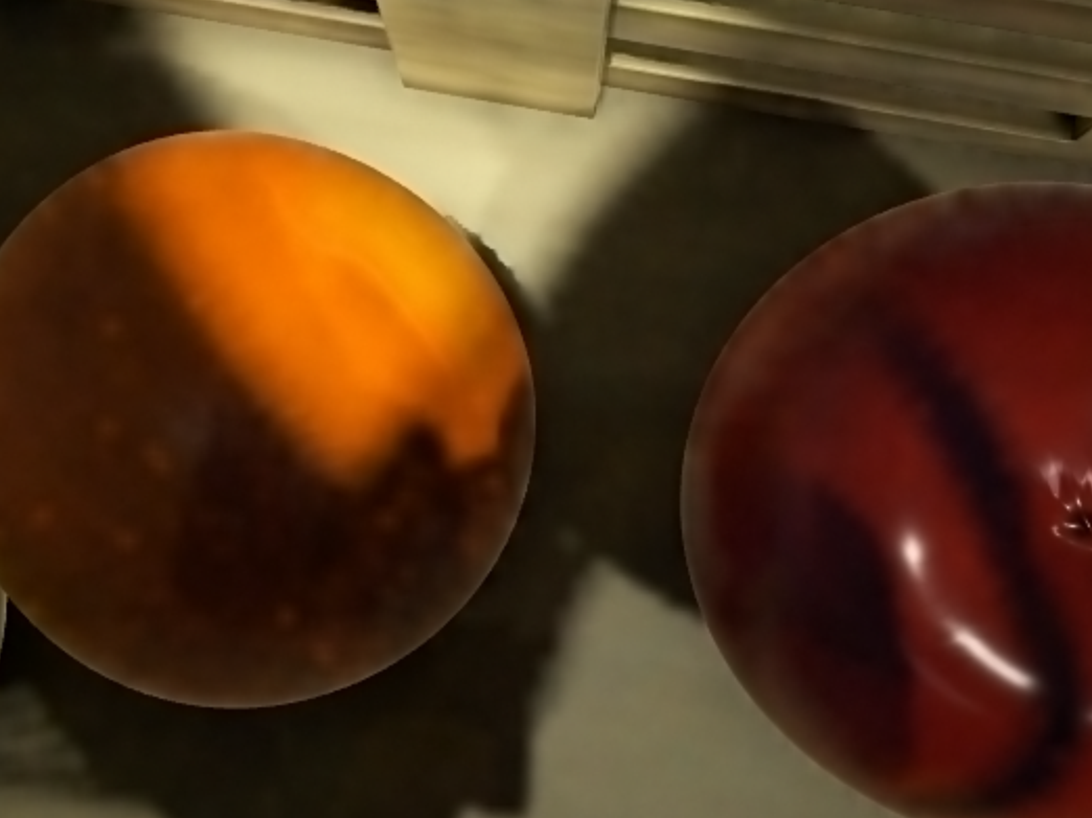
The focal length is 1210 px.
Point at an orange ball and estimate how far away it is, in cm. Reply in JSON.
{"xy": [216, 429], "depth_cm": 12.0}
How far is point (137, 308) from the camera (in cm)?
12.1
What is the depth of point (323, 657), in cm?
13.8
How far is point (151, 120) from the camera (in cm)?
19.4
